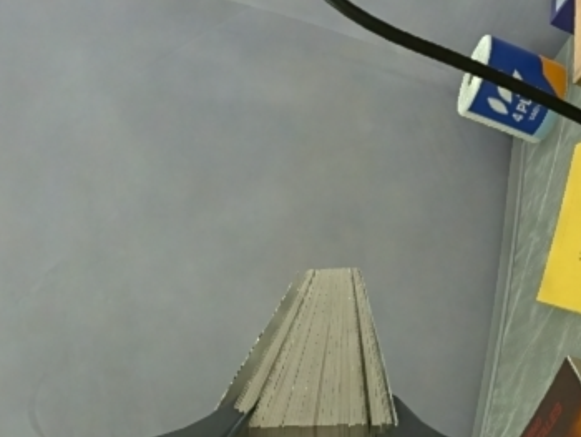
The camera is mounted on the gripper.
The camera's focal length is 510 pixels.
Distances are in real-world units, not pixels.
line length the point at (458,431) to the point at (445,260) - 20.0 centimeters.
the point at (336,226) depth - 57.7 centimeters.
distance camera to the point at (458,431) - 49.0 centimeters.
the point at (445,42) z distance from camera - 64.6 centimeters.
